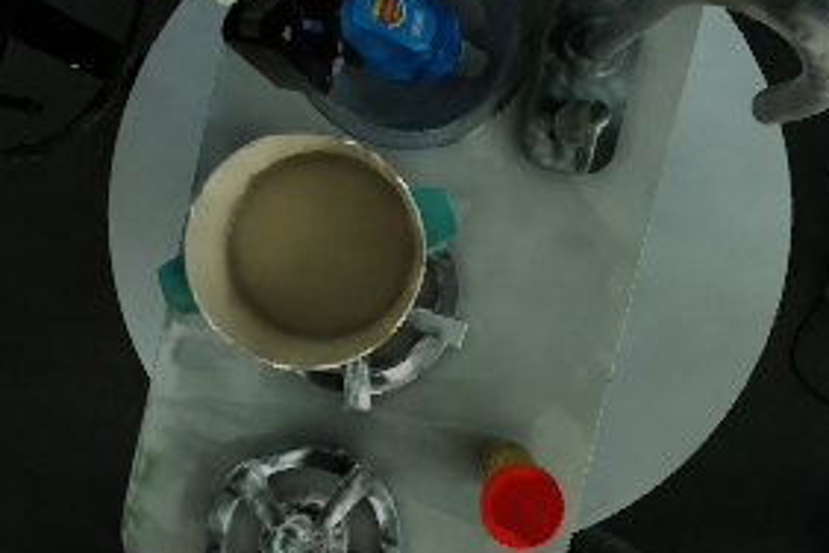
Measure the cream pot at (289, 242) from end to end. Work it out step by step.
Actual size ≈ 12.7 cm
Edge pixels: (197, 194), (411, 306)
Size in the image = √((411 − 197)² + (306 − 194)²) = 242 px
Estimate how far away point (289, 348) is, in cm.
32.0
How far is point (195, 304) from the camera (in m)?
0.300
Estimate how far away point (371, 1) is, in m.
0.346
